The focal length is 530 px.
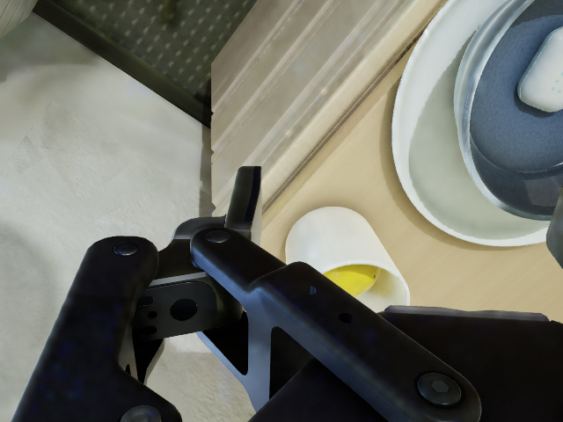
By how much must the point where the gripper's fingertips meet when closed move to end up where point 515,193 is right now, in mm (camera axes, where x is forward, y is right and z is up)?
(252, 147, 5)

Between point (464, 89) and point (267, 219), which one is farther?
point (267, 219)

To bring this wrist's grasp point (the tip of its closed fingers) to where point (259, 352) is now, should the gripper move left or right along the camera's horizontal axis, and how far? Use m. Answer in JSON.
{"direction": "left", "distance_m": 0.042}

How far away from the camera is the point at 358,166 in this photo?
0.456 m

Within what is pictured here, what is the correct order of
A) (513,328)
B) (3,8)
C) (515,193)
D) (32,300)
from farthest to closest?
(3,8) → (32,300) → (515,193) → (513,328)

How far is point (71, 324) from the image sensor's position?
89 mm

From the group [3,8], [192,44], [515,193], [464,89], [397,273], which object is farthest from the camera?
[192,44]

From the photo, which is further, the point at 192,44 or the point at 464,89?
the point at 192,44

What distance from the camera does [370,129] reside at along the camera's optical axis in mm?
440

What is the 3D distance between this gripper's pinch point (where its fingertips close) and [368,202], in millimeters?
309

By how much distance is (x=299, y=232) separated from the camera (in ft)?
1.464

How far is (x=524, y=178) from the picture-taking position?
0.434 metres

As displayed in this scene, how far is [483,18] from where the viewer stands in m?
0.394

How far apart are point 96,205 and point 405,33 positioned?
15.50 inches

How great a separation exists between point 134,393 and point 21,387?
372 millimetres

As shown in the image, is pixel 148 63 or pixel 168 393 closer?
pixel 168 393

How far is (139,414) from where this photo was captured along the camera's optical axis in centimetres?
7.3

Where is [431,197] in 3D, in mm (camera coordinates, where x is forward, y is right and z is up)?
(472, 133, 12)

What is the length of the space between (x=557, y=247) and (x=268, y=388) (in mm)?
100

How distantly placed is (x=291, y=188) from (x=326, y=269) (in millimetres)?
112

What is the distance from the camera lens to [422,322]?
0.315 ft

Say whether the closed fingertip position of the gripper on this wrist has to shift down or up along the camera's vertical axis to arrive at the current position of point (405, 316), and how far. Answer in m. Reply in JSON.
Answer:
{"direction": "down", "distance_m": 0.028}

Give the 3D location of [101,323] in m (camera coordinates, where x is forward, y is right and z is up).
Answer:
(0.090, -0.030, -0.019)

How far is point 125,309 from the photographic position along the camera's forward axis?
0.094m

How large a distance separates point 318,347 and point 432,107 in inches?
14.83

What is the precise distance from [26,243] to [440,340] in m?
0.490

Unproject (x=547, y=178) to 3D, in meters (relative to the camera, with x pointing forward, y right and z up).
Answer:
(0.436, 0.217, 0.027)
